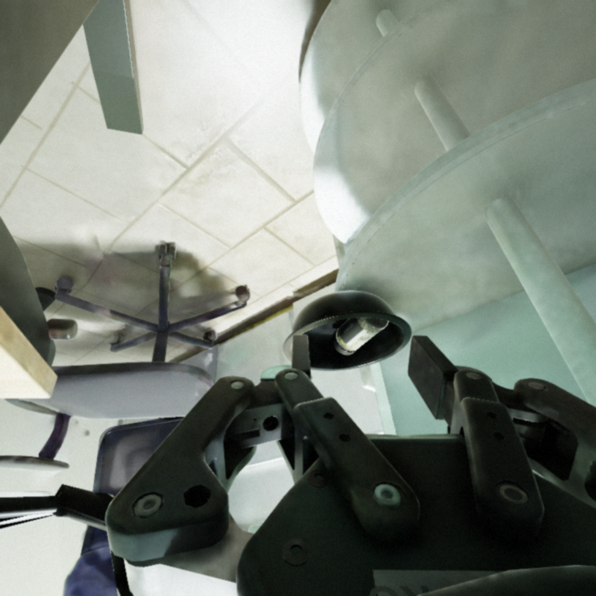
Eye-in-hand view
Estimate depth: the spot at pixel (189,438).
89 millimetres
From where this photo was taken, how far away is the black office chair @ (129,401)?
1106 millimetres
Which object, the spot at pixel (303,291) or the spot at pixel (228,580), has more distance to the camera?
the spot at pixel (303,291)
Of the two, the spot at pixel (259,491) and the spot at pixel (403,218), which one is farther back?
the spot at pixel (259,491)
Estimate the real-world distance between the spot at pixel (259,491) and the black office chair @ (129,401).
558 millimetres
